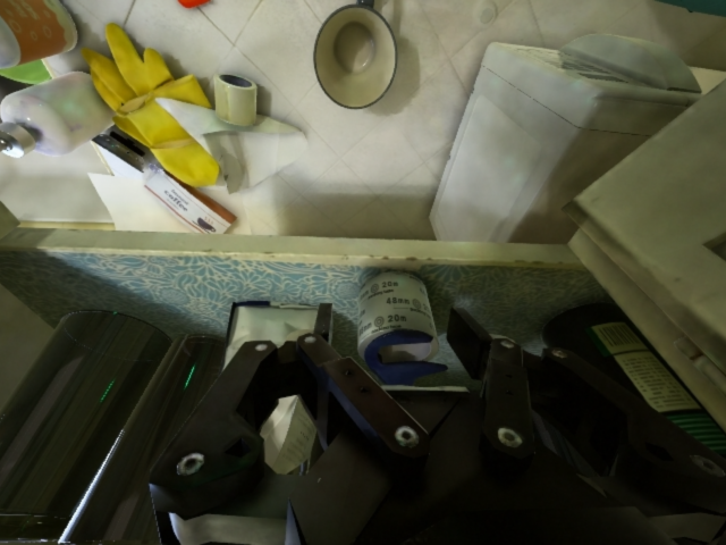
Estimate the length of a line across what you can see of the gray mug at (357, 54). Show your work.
Actual span ~ 9.7 cm
Edge pixels: (313, 54), (396, 54)
Span in the image = 396 - 313 = 83 px
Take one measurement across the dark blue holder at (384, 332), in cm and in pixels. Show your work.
Actual span ~ 5.2 cm
Edge pixels: (357, 340), (433, 319)
Span in the image = sqrt((433 - 357)**2 + (340 - 319)**2) = 79 px
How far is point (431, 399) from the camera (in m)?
0.094
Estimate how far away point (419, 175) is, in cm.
54.5
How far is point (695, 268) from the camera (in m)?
0.135
